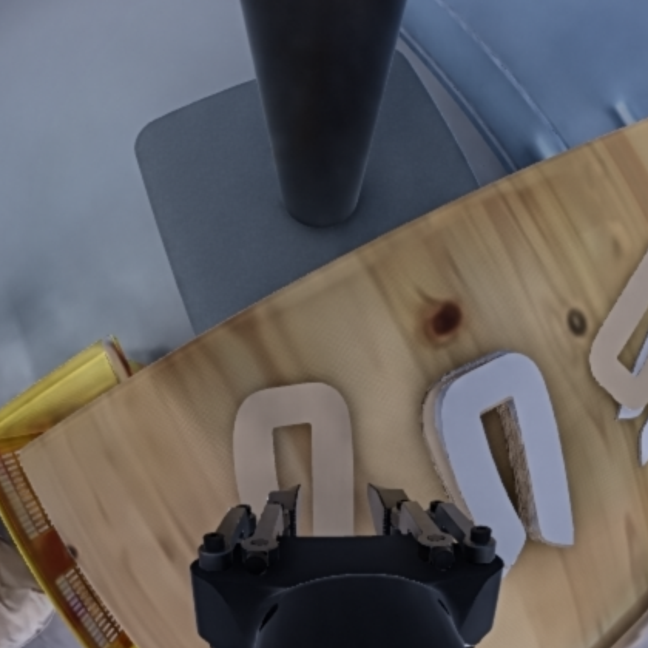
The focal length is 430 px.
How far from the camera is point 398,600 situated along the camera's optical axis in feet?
0.234

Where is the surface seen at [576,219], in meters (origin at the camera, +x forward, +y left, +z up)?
(0.245, -0.165, 0.072)

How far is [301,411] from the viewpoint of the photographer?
0.228m

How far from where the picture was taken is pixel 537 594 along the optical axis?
22.2 cm

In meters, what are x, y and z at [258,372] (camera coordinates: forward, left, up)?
(0.232, 0.036, -0.026)

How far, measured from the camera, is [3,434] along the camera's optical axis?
0.694 m

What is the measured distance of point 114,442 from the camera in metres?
0.227

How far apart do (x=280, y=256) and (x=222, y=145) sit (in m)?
0.238

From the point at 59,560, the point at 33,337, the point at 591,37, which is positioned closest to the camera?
the point at 591,37

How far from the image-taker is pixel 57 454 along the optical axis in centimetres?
22.5

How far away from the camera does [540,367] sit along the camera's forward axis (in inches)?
9.27

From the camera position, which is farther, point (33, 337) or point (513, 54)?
point (33, 337)

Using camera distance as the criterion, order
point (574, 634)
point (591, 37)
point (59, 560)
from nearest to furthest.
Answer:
point (574, 634) → point (591, 37) → point (59, 560)

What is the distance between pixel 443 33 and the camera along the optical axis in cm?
86.2

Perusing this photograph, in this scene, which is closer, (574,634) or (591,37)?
(574,634)

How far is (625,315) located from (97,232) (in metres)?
1.076

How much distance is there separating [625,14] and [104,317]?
47.32 inches

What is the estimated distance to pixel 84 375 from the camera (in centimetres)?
68.6

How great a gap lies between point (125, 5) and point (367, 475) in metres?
1.545

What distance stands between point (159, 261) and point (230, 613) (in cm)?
96.6

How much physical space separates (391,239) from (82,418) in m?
0.211

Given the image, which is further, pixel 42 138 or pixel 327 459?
pixel 42 138

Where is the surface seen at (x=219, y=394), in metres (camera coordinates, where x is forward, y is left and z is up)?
(0.230, 0.058, -0.038)
